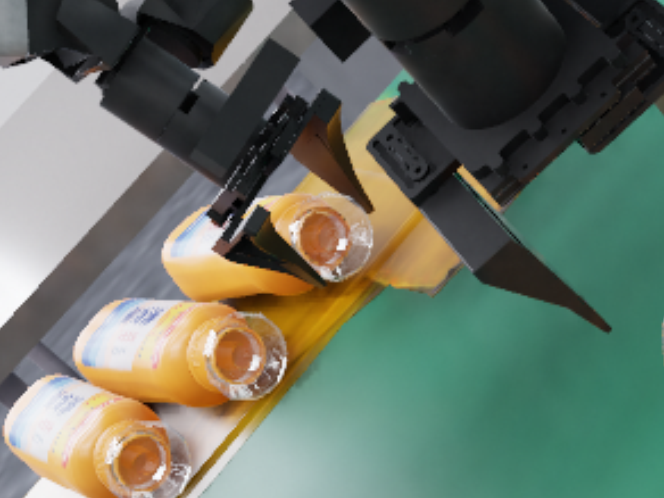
how far is pixel (185,110) from pixel (567,39) in real life
In meters, please.

0.535 meters

What's farther from the viewpoint: pixel (208,105) or pixel (305,299)?

pixel (305,299)

Does pixel (567,39) lie beyond 1 meter of the camera? (Y/N)

N

How far is pixel (185,110) from where the picture was taken in meters?

1.169 meters

Need depth of pixel (424,237) from the camera. In meters, please.

1.257 meters

